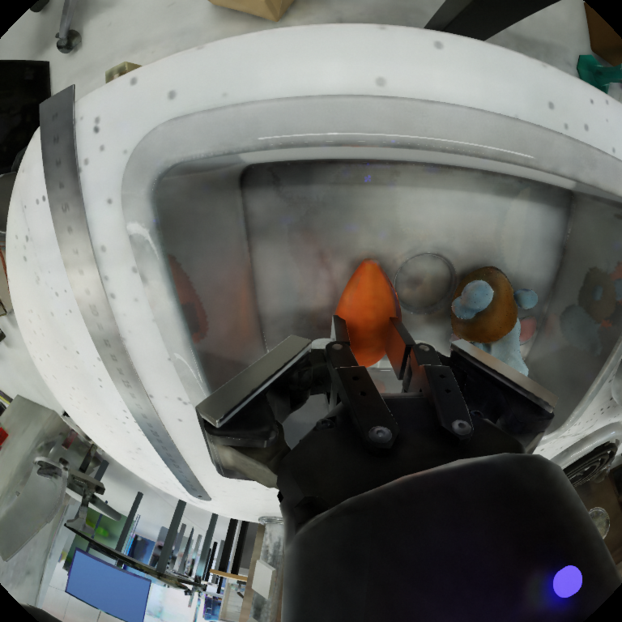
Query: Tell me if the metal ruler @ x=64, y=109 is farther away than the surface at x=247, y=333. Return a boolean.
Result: false
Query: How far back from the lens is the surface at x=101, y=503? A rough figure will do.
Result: Close to 99 centimeters.
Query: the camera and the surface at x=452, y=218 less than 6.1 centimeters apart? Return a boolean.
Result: false
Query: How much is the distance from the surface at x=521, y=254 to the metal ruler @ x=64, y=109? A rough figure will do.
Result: About 24 centimeters.
